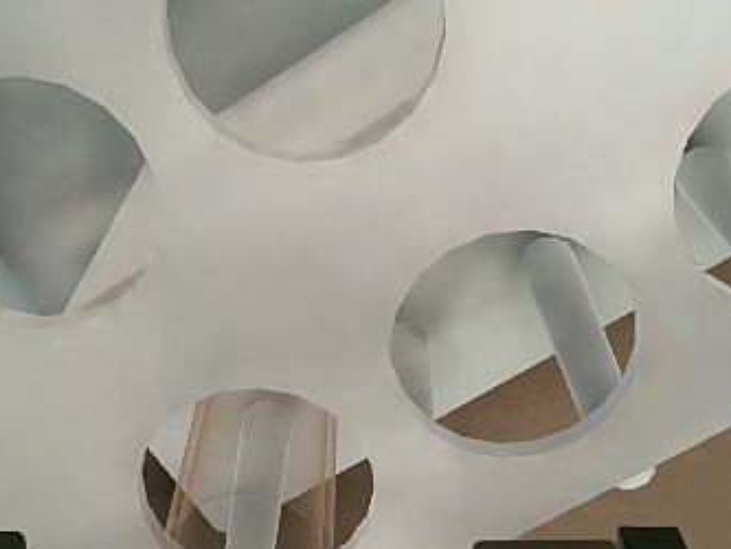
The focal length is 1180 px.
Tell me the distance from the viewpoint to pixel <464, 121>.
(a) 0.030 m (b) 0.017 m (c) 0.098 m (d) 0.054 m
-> (c)
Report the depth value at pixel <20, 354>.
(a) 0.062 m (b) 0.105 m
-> (b)
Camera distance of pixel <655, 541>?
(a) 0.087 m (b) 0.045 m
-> (a)
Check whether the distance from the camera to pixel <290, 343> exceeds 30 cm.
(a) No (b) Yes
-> (a)
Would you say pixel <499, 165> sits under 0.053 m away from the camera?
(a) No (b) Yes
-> (a)
